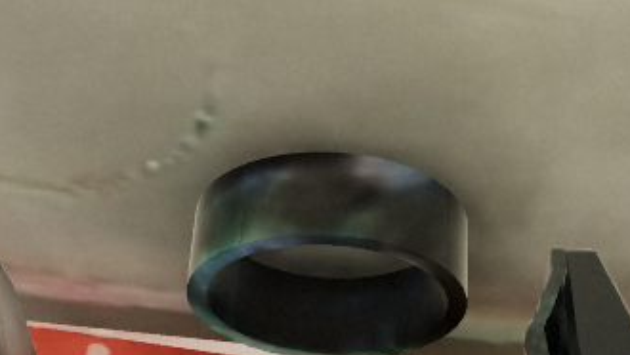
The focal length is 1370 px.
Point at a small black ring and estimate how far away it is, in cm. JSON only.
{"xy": [317, 323], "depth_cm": 11.5}
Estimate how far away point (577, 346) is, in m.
0.086
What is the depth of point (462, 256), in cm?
10.5
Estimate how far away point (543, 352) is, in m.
0.084
